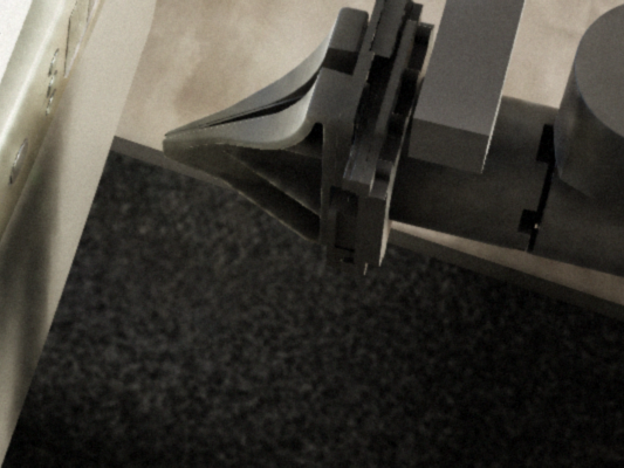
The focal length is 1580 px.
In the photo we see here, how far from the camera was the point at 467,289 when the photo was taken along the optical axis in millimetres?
1545

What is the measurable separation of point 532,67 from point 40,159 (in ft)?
3.223

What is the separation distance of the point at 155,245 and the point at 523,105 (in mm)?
937

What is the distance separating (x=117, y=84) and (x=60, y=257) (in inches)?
5.37

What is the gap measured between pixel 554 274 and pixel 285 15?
38.4 cm

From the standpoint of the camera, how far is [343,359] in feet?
4.889

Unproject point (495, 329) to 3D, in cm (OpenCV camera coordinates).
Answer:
(17.9, 9.3, 153.4)

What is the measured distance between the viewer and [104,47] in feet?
3.006

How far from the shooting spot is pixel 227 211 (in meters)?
1.527

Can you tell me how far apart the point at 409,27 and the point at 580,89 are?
84 millimetres

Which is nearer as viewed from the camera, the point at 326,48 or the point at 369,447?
the point at 326,48

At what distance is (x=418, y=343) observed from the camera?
1.512 metres

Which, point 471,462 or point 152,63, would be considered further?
point 152,63

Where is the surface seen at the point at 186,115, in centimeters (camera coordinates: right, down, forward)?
(-12.5, -11.8, 156.6)

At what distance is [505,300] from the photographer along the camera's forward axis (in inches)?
60.95

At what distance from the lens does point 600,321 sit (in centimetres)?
156.0

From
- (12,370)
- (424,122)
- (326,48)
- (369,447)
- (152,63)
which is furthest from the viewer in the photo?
(152,63)

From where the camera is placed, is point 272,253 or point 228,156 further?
point 272,253

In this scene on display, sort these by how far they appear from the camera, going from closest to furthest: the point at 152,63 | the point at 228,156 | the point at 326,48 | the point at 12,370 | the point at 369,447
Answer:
the point at 326,48
the point at 228,156
the point at 12,370
the point at 369,447
the point at 152,63

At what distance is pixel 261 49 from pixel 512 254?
0.329 meters

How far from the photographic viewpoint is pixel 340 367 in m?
1.486

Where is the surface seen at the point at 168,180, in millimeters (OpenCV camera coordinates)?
(-140, -52, 1527)

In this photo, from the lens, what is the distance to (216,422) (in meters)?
1.441
